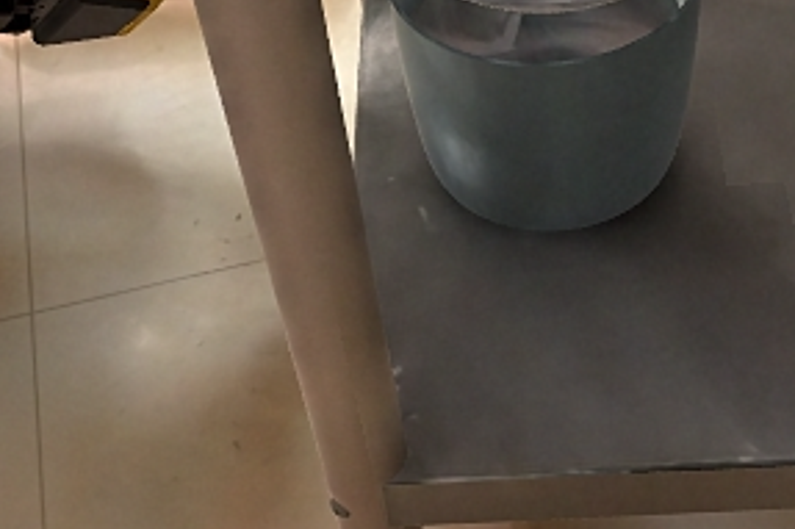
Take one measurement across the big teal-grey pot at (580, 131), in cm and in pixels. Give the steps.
Physical size: about 15.8 cm
Edges: (407, 86), (689, 84)
Size in the image = sqrt((689 - 407)^2 + (86 - 84)^2) = 282 px
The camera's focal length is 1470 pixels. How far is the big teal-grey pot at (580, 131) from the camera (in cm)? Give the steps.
Distance from the camera = focal length * physical size / size in the image = 1470 * 15.8 / 282 = 82.4 cm
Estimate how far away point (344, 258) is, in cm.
63.6
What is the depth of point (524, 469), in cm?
77.1
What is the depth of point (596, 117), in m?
0.79
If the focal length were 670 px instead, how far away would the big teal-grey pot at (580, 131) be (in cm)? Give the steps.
Distance from the camera = focal length * physical size / size in the image = 670 * 15.8 / 282 = 37.5 cm
